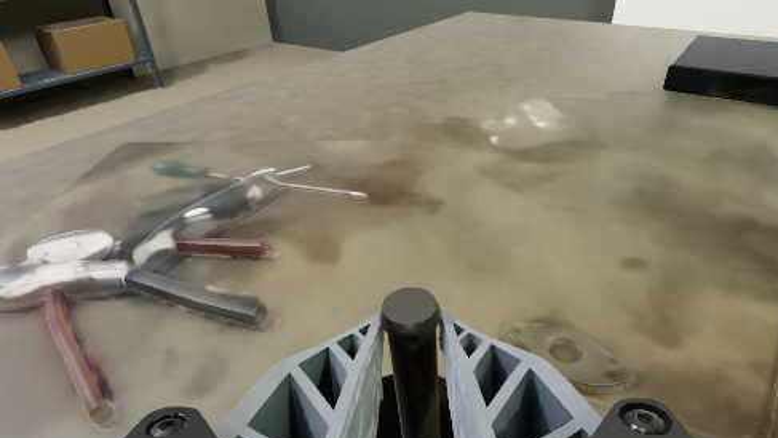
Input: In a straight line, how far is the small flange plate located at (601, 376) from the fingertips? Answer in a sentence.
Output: Distance is 0.216 m.
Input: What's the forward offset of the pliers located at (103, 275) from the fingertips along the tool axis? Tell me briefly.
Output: Roughly 0.232 m.
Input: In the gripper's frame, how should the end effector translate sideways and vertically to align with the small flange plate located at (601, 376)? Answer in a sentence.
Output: It's 0.119 m right and 0.107 m down in the gripper's frame.
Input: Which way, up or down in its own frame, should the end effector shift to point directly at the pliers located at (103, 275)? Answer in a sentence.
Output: Move down.
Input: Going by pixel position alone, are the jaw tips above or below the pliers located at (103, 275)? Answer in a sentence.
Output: The jaw tips appear below the pliers located at (103, 275) in the frame.
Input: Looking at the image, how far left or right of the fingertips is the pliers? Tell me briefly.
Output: Should be 0.241 m left.
